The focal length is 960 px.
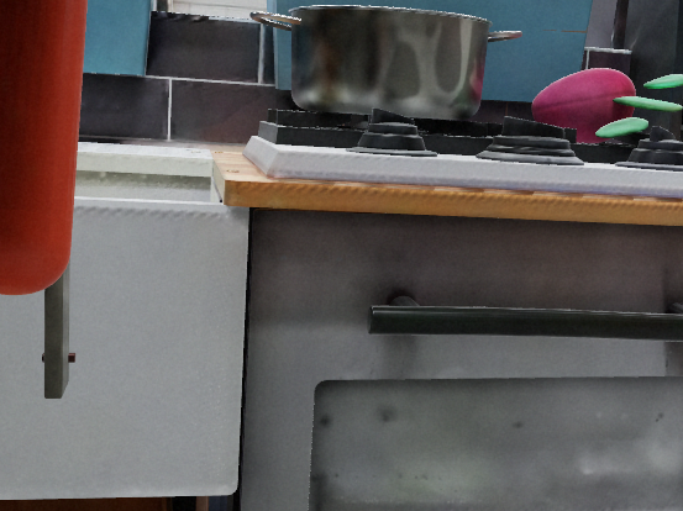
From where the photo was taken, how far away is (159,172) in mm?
618

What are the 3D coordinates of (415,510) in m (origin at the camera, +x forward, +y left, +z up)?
(0.539, -0.042, -0.142)

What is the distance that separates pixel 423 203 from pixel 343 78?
117 mm

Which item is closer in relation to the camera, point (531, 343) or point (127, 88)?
point (531, 343)

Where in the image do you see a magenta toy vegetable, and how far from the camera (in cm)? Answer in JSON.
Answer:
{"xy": [571, 99], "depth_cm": 62.7}

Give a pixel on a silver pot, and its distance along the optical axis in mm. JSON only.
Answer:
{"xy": [367, 58], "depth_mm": 553}

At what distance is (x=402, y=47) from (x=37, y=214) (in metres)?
0.383

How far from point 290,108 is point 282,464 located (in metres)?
0.322

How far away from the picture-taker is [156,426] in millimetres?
480

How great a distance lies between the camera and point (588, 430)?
548 mm

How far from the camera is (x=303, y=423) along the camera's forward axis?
50.6cm

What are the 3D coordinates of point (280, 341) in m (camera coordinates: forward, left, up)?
(0.498, 0.031, -0.044)

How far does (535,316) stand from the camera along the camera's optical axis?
47.9cm

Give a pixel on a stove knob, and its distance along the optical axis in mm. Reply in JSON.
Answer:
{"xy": [387, 126], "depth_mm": 510}

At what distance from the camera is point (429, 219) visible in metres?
0.501

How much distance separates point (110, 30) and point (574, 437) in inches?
16.36

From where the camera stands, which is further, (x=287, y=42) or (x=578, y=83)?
(x=287, y=42)

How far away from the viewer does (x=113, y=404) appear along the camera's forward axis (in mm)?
475

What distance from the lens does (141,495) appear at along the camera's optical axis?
1.589 ft

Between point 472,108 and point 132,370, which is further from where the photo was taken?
point 472,108
